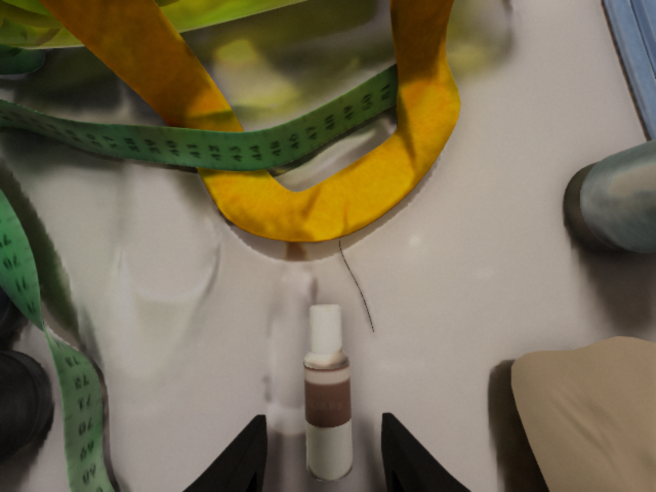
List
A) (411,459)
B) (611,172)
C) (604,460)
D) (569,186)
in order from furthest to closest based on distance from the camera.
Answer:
(569,186)
(611,172)
(604,460)
(411,459)

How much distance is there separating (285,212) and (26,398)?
13.7 cm

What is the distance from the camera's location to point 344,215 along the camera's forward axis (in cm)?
13.5

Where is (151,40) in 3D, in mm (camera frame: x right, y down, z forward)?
(-70, -81, 114)

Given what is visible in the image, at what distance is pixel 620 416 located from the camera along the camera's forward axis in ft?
0.331

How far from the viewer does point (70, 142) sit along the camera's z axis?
146 mm

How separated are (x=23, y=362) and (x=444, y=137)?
22.0 cm

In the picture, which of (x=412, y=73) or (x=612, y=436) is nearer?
(x=612, y=436)

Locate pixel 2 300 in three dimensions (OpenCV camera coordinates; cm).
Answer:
(-14.4, 2.4, 12.7)

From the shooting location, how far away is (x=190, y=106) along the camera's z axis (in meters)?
0.138

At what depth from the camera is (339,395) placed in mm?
119

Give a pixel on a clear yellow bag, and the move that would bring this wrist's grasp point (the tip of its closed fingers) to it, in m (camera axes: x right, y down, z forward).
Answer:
(416,130), offset (0.045, -0.117, 0.047)

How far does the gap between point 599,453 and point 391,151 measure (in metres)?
0.140

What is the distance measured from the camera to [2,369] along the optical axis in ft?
0.402

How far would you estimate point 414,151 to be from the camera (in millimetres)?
138

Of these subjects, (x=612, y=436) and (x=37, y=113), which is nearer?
(x=612, y=436)

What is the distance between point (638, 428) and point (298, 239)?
137 millimetres

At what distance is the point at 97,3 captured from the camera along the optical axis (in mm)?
94

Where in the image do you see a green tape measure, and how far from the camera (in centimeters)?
[279, 147], 13.5 centimeters
